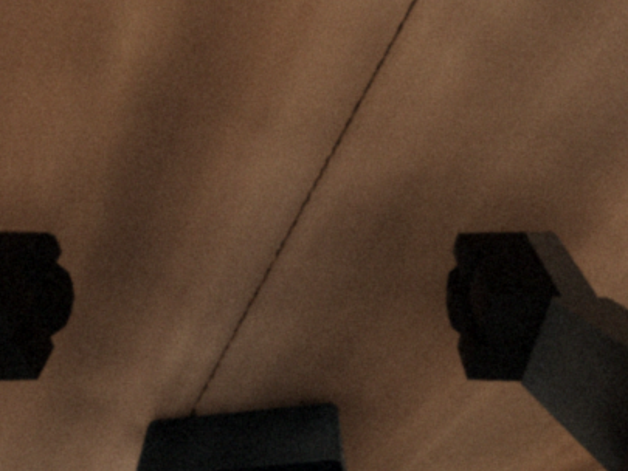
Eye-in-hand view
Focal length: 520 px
1. distance from camera to the spot at x=594, y=237?
Approximately 12.6 cm.
2. Which has more distance from the camera: the spot at x=155, y=103 or the spot at x=20, y=340?
I'd go with the spot at x=155, y=103.
3. Quick check: how far is the spot at x=20, y=340 from the spot at x=199, y=315?
They're about 6.4 cm apart.
4. Please compare the spot at x=144, y=127 and the spot at x=199, y=315 and say which is nearer to the camera.
the spot at x=144, y=127
5. depth from camera for the spot at x=439, y=55
Looks like 9.8 cm.
6. Range to the spot at x=301, y=59?
Approximately 9.9 cm.
7. What's the spatial distance between the spot at x=301, y=59 and the spot at x=594, y=237?
The distance is about 8.2 cm.
